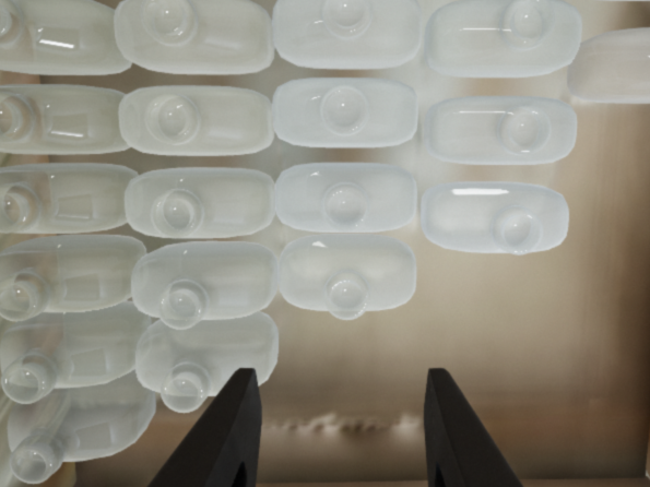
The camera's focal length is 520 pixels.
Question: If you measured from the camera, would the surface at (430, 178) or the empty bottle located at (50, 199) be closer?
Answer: The empty bottle located at (50, 199) sits closer.

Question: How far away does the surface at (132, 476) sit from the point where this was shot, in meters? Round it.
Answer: 0.19 m from the camera.

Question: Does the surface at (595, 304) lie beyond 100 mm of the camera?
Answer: Yes.

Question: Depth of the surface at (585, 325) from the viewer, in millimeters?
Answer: 171 mm from the camera.

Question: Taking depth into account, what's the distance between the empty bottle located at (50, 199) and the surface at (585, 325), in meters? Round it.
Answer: Roughly 0.17 m.

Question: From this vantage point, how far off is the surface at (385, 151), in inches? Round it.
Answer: It's roughly 6 in from the lens.

